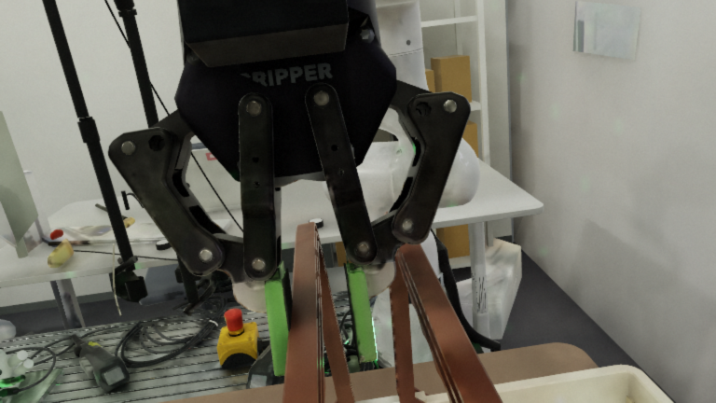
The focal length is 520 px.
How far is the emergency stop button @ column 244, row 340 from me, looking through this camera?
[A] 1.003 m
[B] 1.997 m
[A] 1.003 m
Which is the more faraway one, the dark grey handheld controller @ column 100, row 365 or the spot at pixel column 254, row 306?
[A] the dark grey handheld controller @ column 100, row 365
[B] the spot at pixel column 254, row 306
[A] the dark grey handheld controller @ column 100, row 365
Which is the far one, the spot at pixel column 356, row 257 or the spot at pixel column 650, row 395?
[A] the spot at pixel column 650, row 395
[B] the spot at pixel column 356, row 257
[A] the spot at pixel column 650, row 395
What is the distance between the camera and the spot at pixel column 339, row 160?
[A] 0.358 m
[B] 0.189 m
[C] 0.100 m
[B] 0.189 m
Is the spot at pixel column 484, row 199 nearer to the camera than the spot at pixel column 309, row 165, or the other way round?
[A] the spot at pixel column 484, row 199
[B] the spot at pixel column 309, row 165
[B] the spot at pixel column 309, row 165
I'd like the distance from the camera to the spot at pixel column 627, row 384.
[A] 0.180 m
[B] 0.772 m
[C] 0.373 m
[C] 0.373 m
